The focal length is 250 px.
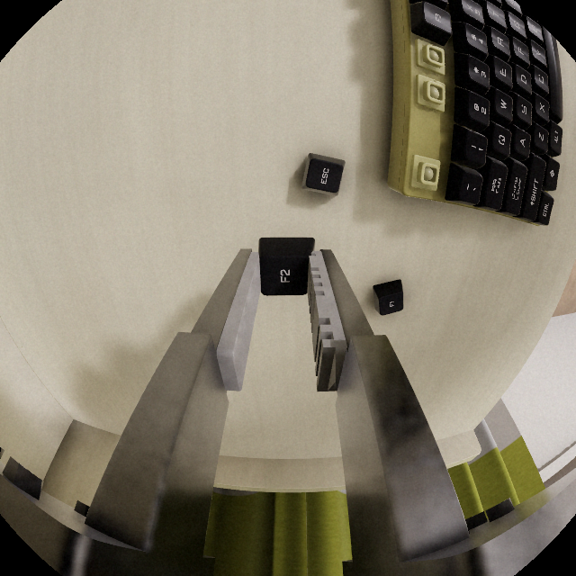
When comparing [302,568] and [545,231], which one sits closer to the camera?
[545,231]

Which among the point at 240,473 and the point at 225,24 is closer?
the point at 225,24

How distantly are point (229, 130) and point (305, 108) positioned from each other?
0.120 ft

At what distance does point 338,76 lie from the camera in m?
0.09

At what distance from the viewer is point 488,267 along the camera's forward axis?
0.439 feet

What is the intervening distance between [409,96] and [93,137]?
6.38 inches

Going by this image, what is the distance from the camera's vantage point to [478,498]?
24.4 centimetres

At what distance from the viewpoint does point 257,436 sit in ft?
0.77

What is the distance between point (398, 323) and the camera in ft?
0.51

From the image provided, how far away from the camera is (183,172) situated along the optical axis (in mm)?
110

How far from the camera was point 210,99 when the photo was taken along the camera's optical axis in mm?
92

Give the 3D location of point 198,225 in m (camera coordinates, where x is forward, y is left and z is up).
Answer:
(0.124, 0.047, 0.033)

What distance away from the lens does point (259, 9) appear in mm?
66

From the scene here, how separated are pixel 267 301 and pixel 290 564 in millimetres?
364

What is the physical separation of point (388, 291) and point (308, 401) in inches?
4.78

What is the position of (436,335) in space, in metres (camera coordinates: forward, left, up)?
(0.162, -0.110, -0.035)

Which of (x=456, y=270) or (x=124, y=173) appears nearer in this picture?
(x=124, y=173)

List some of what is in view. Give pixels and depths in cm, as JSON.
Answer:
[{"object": "black esc keycap", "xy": [327, 176], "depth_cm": 10.3}, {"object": "keyboard", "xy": [461, 95], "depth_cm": 6.7}]
